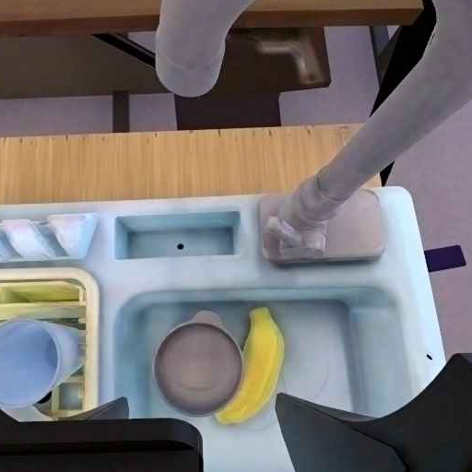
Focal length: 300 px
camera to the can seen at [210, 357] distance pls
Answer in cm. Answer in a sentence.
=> The can seen at [210, 357] appears at a camera distance of 21.8 cm.
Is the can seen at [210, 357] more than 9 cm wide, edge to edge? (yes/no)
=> no
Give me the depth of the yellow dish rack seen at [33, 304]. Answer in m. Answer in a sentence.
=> Relative to the camera, the yellow dish rack seen at [33, 304] sits at a depth of 0.207 m.
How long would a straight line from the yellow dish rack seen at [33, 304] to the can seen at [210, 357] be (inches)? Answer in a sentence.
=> The segment joining the yellow dish rack seen at [33, 304] and the can seen at [210, 357] has a length of 5.0 in.
